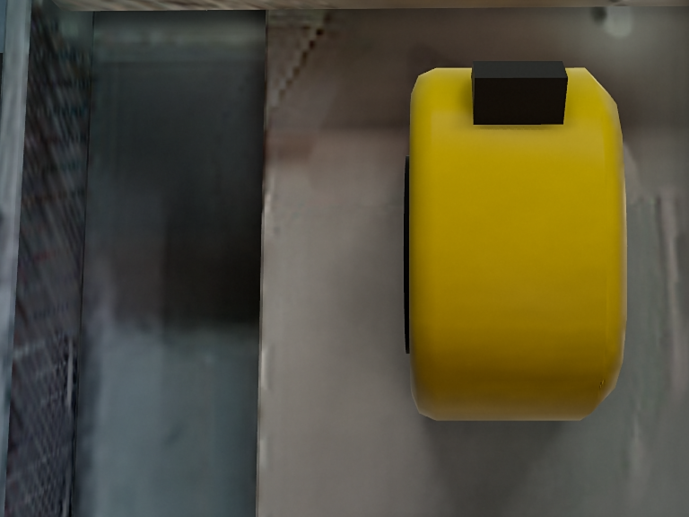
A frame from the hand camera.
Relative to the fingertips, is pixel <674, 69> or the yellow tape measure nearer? the yellow tape measure
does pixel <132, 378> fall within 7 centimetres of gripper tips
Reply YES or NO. NO
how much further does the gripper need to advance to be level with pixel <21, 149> 8.4 centimetres
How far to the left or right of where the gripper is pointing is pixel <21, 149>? 8.9 centimetres left
